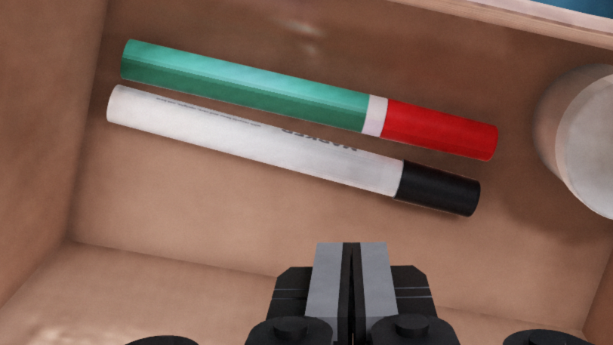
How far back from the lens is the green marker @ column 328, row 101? 29.7 cm or so.
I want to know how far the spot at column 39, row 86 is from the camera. Somewhere near 25.3 cm.
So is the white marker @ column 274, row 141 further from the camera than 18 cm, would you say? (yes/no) yes
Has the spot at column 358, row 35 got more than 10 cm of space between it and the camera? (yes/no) yes
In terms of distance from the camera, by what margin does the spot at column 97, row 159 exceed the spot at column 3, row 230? Something like 6.9 cm.
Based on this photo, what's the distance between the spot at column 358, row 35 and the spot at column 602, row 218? approx 12.5 cm
